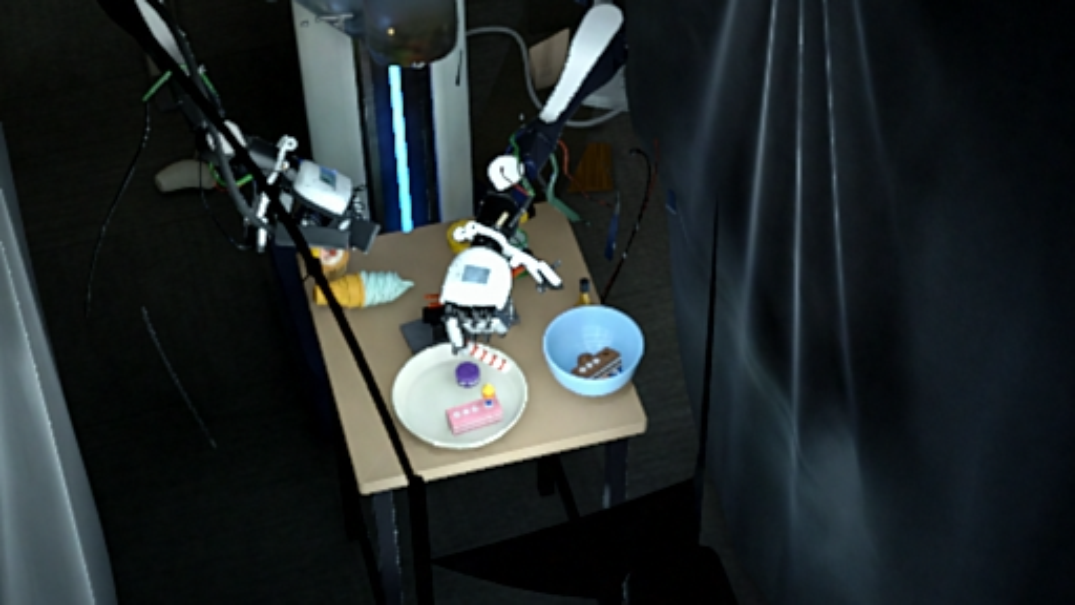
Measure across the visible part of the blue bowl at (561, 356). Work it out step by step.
True size ≈ 14.6 cm
Opposite edges: (544, 350), (641, 350)
Size in the image = 641 − 544 = 97 px
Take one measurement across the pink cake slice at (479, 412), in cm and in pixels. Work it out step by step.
True size ≈ 8.3 cm
Opposite edges: (447, 423), (501, 406)
Size in the image = √((501 − 447)² + (423 − 406)²) = 57 px
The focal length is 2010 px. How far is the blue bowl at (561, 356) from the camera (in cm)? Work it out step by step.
Distance = focal length × true size / size in the image = 2010 × 14.6 / 97 = 302.5 cm
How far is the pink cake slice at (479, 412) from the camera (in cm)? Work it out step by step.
Distance = focal length × true size / size in the image = 2010 × 8.3 / 57 = 292.7 cm
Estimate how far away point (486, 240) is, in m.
2.877
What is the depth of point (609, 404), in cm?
300.5
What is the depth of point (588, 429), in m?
2.973
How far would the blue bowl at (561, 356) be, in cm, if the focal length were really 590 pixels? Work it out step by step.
Distance = focal length × true size / size in the image = 590 × 14.6 / 97 = 88.8 cm
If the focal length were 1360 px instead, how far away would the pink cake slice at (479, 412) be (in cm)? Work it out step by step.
Distance = focal length × true size / size in the image = 1360 × 8.3 / 57 = 198.0 cm
